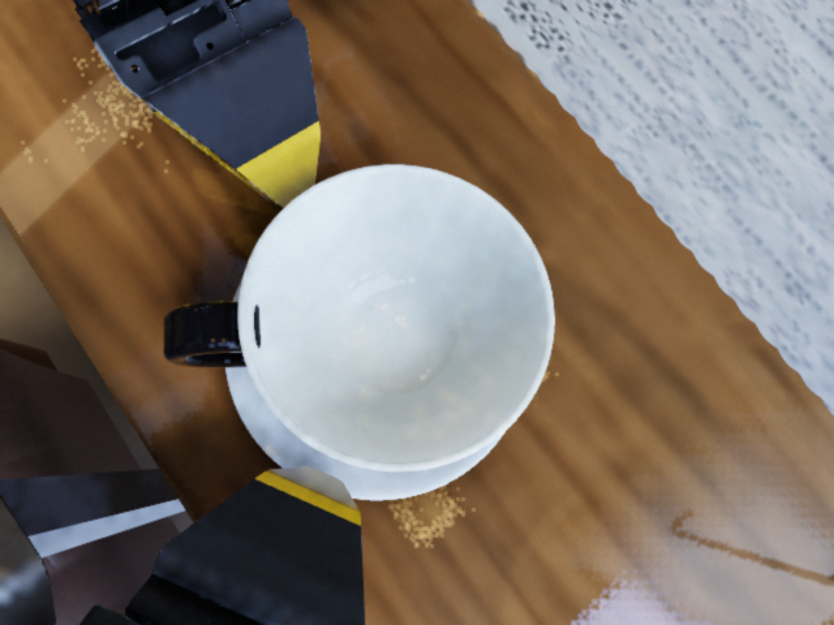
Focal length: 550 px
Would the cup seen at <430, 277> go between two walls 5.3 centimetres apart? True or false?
false

